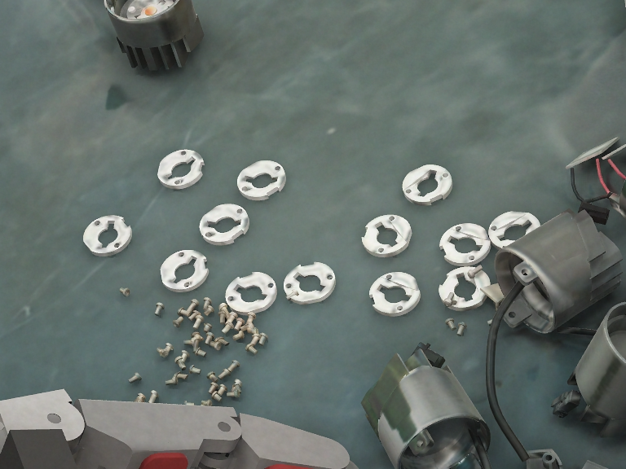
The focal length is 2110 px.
The vector from the white holder ring at [447, 294] to the grey lamp housing at [416, 396] has a length of 3.9 in.
The z-distance from the camera to the white holder ring at [447, 294] is 39.6 in.
The distance between the lens and the grey lamp housing at [416, 396] is 36.2 in.
From the viewpoint of this photo, the spot at [121, 236] is 42.3 in away.
Between the spot at [584, 381] and the spot at [273, 164], the one that comes first in depth is the spot at [584, 381].
The spot at [94, 432] sits 34.6 in from the camera.
The estimated depth of the spot at [91, 245] from the camera is 42.3 in.
The estimated depth of the spot at [405, 178] from the camera is 41.7 in.
